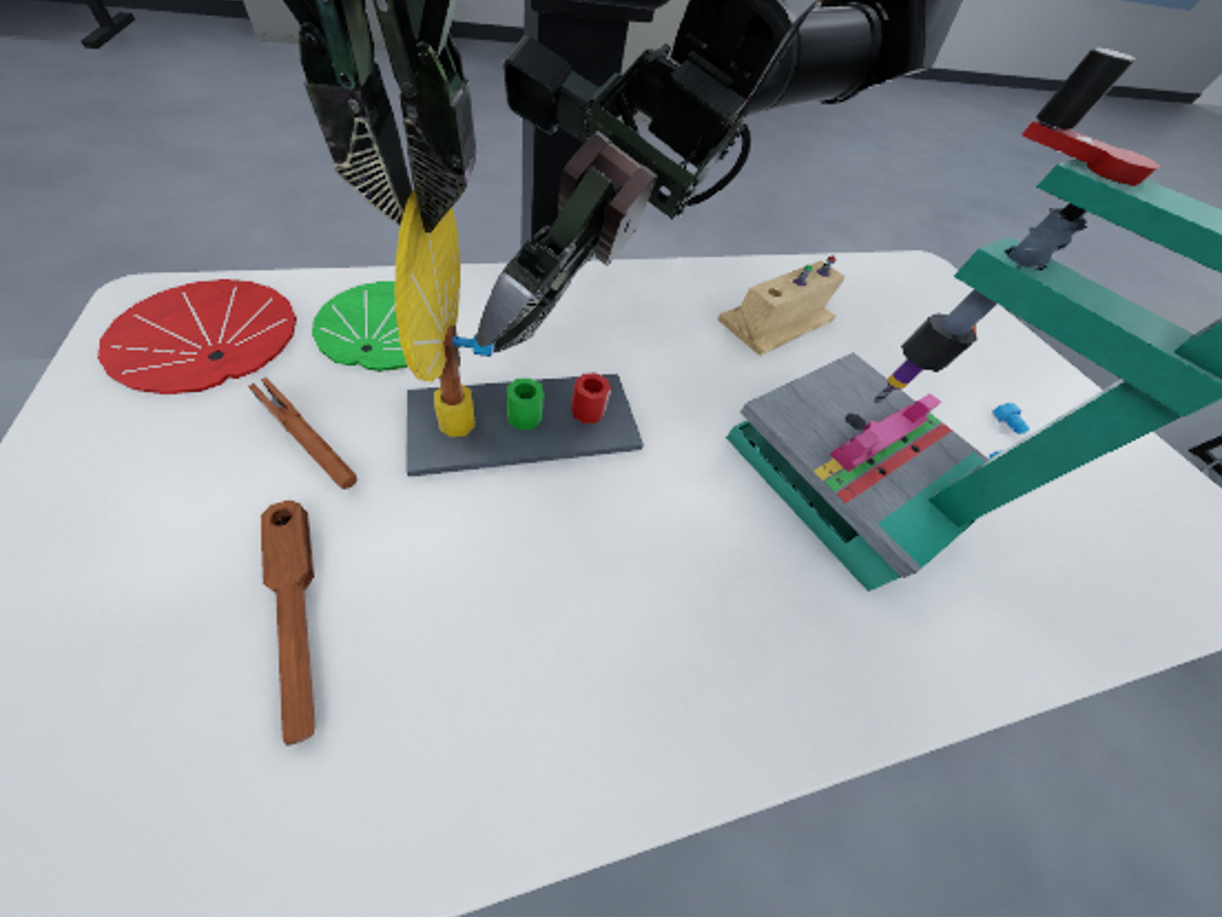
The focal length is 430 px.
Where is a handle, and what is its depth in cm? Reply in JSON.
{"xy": [293, 577], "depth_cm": 30.8}
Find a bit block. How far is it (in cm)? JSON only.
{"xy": [784, 322], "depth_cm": 54.4}
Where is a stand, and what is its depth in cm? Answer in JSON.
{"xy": [435, 435], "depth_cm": 39.9}
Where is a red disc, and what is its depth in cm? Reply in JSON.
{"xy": [138, 348], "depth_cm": 42.6}
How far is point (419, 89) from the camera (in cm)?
18.1
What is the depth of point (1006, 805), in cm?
95.4
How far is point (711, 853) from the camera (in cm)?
85.2
